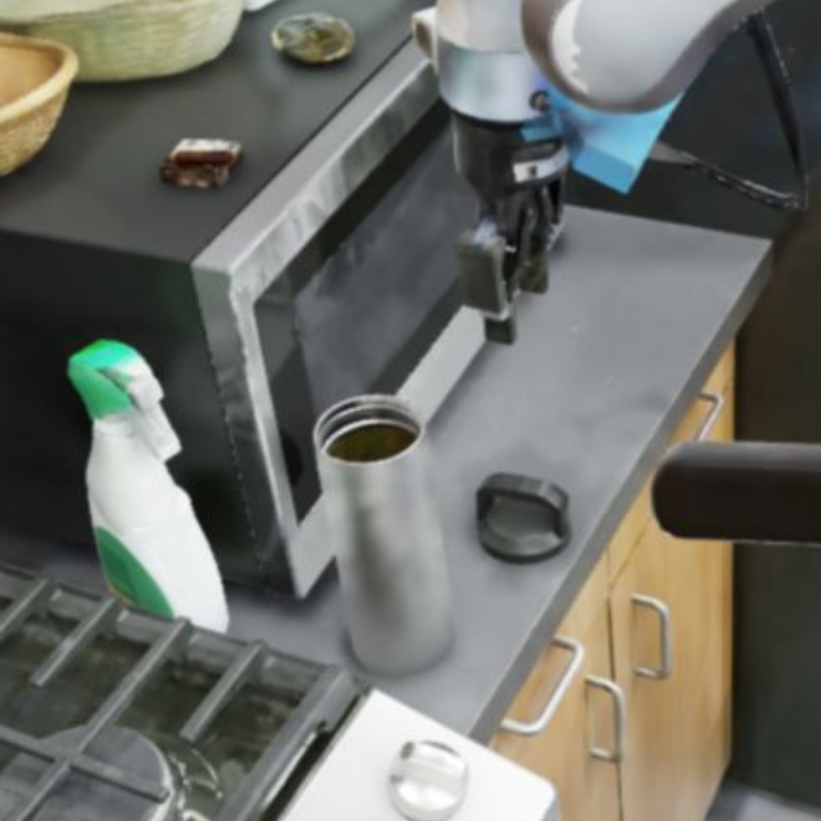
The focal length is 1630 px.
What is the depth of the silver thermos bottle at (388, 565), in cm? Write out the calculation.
Actual size: about 20.6 cm
Edges: (364, 395), (404, 675)
Size in pixels = sqrt((404 - 364)^2 + (675 - 395)^2) = 283 px
Distance from the camera = focal length * actual size / size in pixels = 1630 * 20.6 / 283 = 118.7 cm
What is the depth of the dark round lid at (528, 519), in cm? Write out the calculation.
Actual size: about 7.5 cm
Edges: (477, 519), (572, 519)
Size in pixels = 572 - 477 = 95 px
Distance from the camera = focal length * actual size / size in pixels = 1630 * 7.5 / 95 = 128.7 cm
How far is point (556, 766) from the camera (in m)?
1.409
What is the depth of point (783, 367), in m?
1.659
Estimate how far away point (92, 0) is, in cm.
134.9
